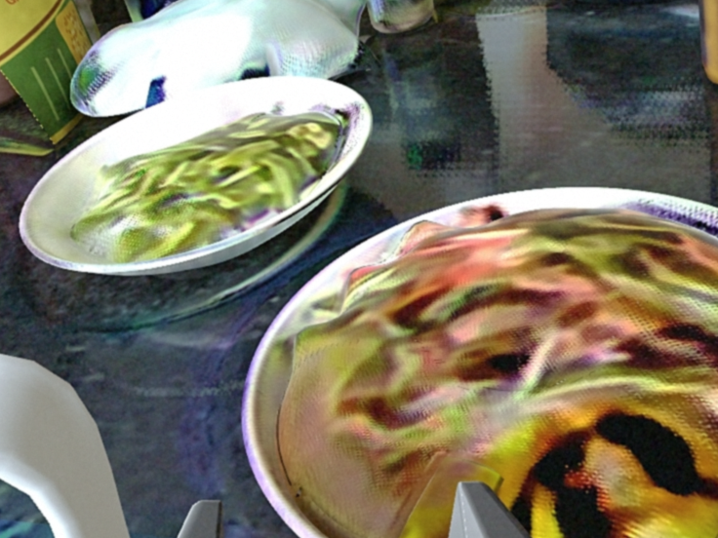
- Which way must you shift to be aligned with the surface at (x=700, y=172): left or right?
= right
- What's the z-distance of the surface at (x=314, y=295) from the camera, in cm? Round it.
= 33
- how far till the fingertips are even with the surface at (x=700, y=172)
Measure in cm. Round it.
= 25
